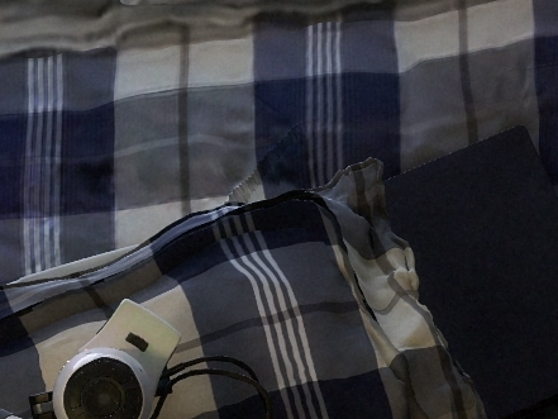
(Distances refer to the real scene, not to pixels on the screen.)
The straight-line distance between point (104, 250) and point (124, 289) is 49 cm.
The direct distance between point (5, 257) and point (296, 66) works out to 38 cm.
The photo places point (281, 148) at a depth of 481 cm.
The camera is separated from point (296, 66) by 486 cm.
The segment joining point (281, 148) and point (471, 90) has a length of 21 cm.
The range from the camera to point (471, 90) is 481 cm.
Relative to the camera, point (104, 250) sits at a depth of 475 cm.
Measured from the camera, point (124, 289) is 427 cm away.
